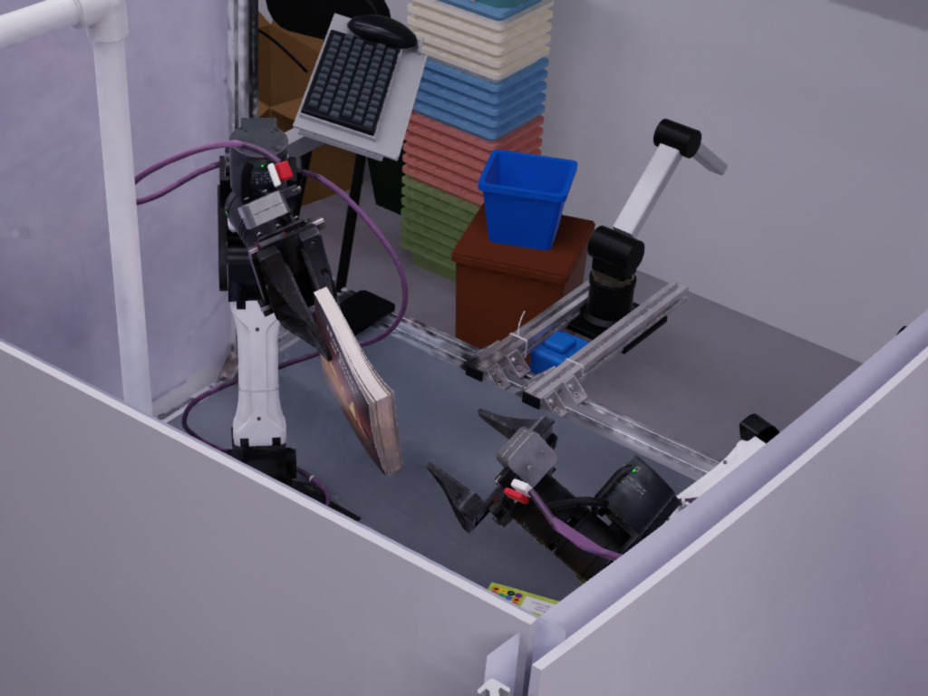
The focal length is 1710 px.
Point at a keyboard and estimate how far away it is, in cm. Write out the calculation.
Pixel: (360, 69)
Opposite edges: (316, 70), (386, 92)
Apparent size = sqrt((386 - 316)^2 + (92 - 70)^2) = 73 px
True size ≈ 10.3 cm
Distance from the camera = focal length * true size / apparent size = 1710 * 10.3 / 73 = 241.3 cm
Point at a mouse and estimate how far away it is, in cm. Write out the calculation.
Pixel: (367, 25)
Opposite edges: (349, 20), (417, 40)
Apparent size = sqrt((417 - 349)^2 + (40 - 20)^2) = 71 px
True size ≈ 10.3 cm
Distance from the camera = focal length * true size / apparent size = 1710 * 10.3 / 71 = 248.1 cm
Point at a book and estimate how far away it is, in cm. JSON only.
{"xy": [356, 403], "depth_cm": 164.0}
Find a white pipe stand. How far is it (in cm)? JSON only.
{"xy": [117, 166], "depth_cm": 145.5}
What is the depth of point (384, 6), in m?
3.458
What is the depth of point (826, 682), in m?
1.019
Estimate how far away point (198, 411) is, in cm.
243.3
